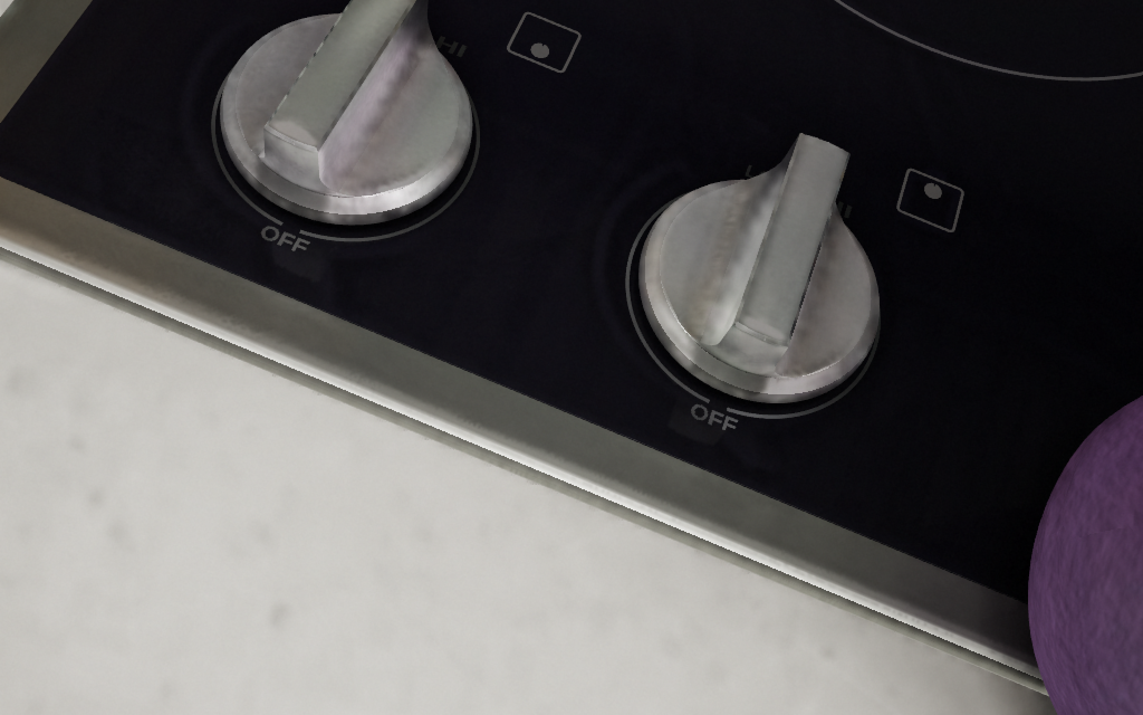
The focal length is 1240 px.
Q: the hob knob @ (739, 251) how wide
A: 4.1 centimetres
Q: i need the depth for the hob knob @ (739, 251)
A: 20.4 centimetres
